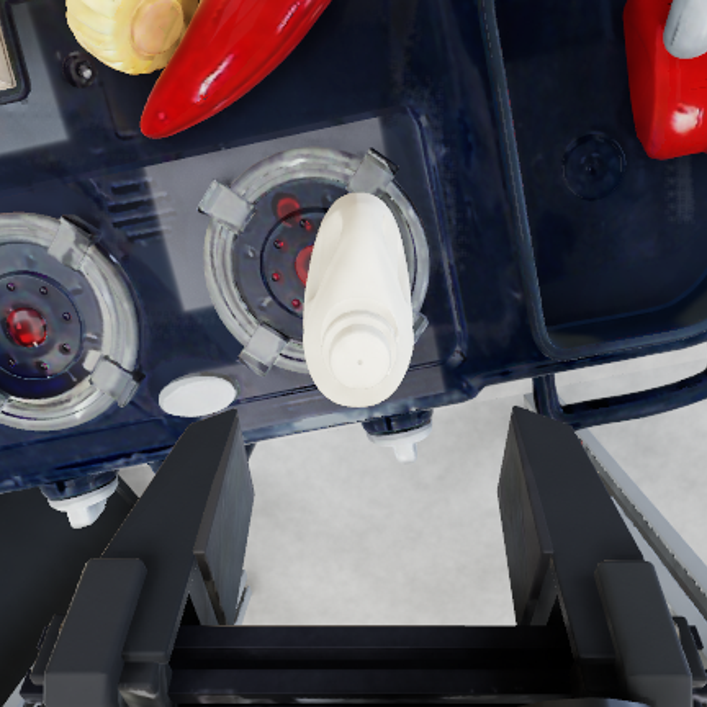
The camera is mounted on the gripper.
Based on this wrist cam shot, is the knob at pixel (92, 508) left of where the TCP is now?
Yes

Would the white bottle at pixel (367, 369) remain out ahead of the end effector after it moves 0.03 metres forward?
No

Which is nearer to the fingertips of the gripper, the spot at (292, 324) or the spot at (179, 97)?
The spot at (292, 324)

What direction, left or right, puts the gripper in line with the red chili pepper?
Left

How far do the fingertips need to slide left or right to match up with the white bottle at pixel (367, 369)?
0.002 metres left

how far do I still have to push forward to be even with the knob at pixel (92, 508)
0.077 metres

